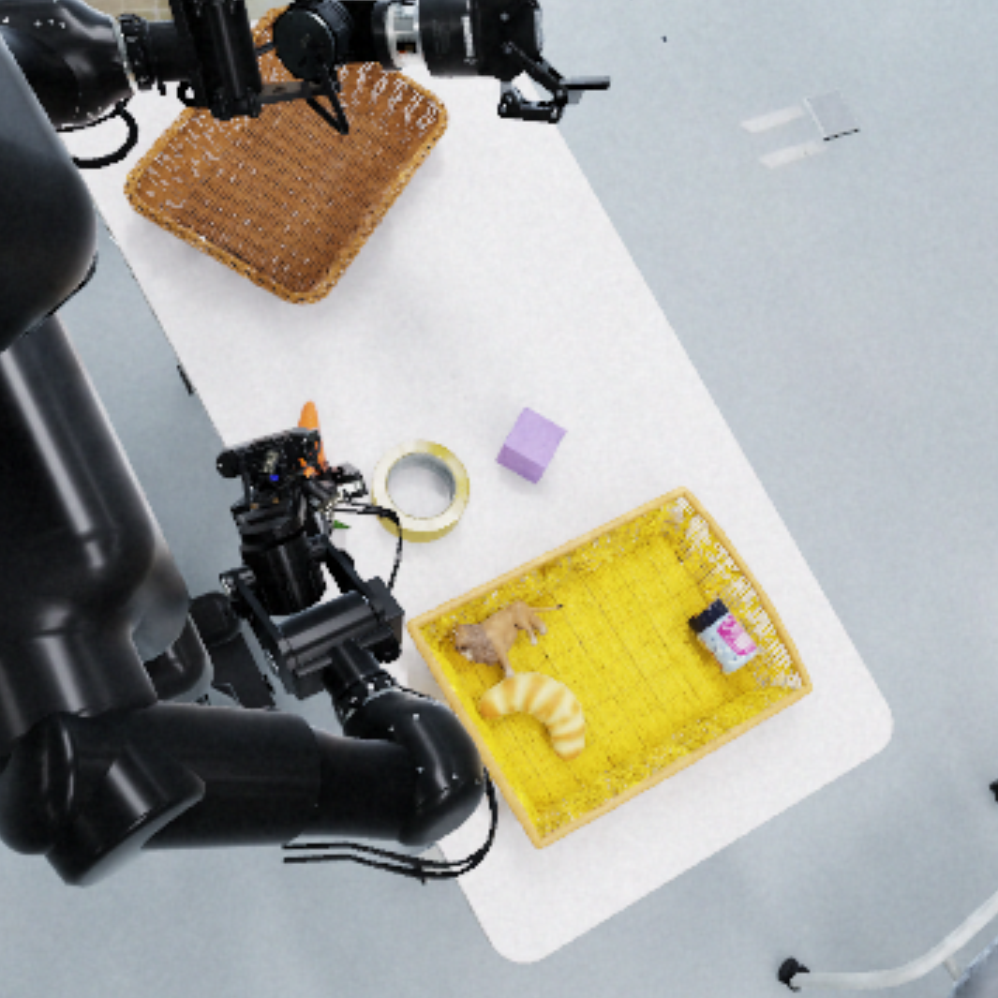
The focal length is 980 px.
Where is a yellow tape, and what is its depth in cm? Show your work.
Location: (392, 462)
Edge pixels: (390, 450), (455, 526)
Span in the image = sqrt((455 - 390)**2 + (526 - 450)**2) = 100 px
Real span ~ 11.6 cm
Distance from the camera = focal length * real span / span in the image = 980 * 11.6 / 100 = 113.7 cm
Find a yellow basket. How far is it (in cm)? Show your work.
Location: (633, 664)
Edge pixels: (551, 549), (678, 772)
Span in the image = sqrt((678 - 551)**2 + (772 - 549)**2) = 257 px
Real span ~ 29.0 cm
Distance from the camera = focal length * real span / span in the image = 980 * 29.0 / 257 = 110.6 cm
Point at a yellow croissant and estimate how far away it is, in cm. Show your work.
Location: (513, 698)
Edge pixels: (497, 686), (584, 732)
Span in the image = sqrt((584 - 497)**2 + (732 - 686)**2) = 98 px
Real span ~ 11.2 cm
Distance from the camera = focal length * real span / span in the image = 980 * 11.2 / 98 = 112.0 cm
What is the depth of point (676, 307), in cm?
220.6
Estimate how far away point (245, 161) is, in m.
1.20
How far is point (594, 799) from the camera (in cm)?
109.1
